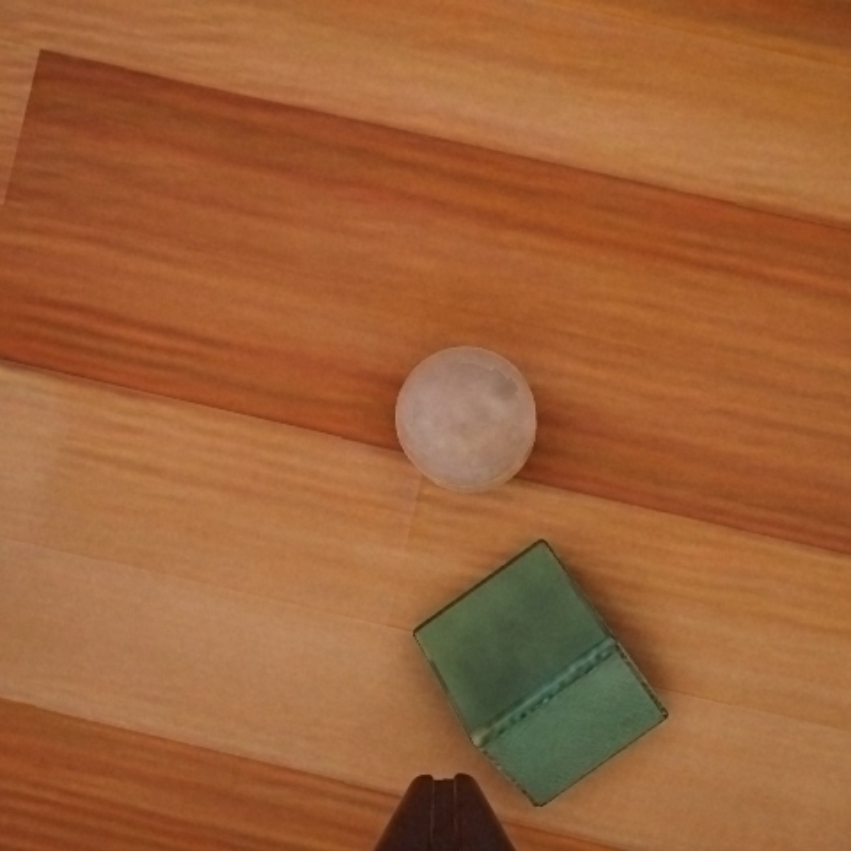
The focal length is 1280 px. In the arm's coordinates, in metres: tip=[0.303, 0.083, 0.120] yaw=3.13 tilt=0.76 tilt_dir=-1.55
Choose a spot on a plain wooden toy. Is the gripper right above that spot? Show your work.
Plain wooden toy: at (458, 426)
Going straight down, the gripper lands at: (460, 644)
Gap right in the picture: about 0.001 m
Gap up in the picture: about 0.038 m
Picture right, in the arm's axes = (cos(yaw), sin(yaw)) = (cos(3.13), sin(3.13)) = (-1.000, 0.012)
Picture up, in the arm's axes = (-sin(yaw), cos(yaw)) = (-0.012, -1.000)
Move = gap right * picture right + gap up * picture up = 0.001 * (-1.000, 0.012) + 0.038 * (-0.012, -1.000) = (-0.001, -0.038) m
New position = tip + move = (0.303, 0.083) + (-0.001, -0.038) = (0.302, 0.045) m
Distance to move = sqrt((-0.001)^2 + (-0.038)^2) = 0.038 m
Lined up (within 0.02 m)? 0.038 >= 0.02, so no
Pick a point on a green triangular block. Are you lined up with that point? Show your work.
Green triangular block: at (564, 676)
Going straight down, the gripper lands at: (460, 644)
Gap right in the picture: about 0.018 m
Gap up in the picture: about -0.003 m
Picture right, in the arm's axes = (cos(yaw), sin(yaw)) = (cos(3.13), sin(3.13)) = (-1.000, 0.012)
Picture up, in the arm's axes = (-sin(yaw), cos(yaw)) = (-0.012, -1.000)
Move = gap right * picture right + gap up * picture up = 0.018 * (-1.000, 0.012) + (-0.003) * (-0.012, -1.000) = (-0.018, 0.003) m
New position = tip + move = (0.303, 0.083) + (-0.018, 0.003) = (0.285, 0.086) m
Distance to move = sqrt((-0.018)^2 + 0.003^2) = 0.018 m
Lined up (within 0.02 m)? 0.018 < 0.02, so yes
